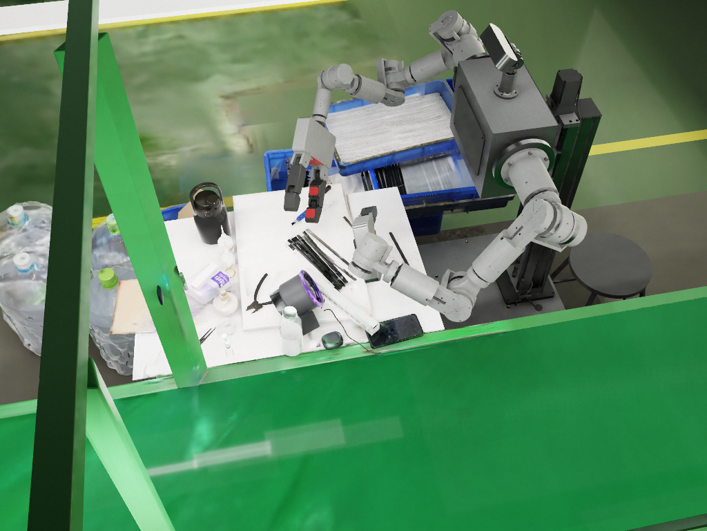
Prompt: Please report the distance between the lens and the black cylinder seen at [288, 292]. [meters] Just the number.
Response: 2.09

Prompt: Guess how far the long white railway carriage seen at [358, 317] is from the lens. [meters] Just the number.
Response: 2.16

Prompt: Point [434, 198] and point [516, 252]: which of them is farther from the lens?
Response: point [434, 198]

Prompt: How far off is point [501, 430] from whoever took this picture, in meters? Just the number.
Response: 1.99

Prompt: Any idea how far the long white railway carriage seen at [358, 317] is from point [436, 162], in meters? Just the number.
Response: 1.00

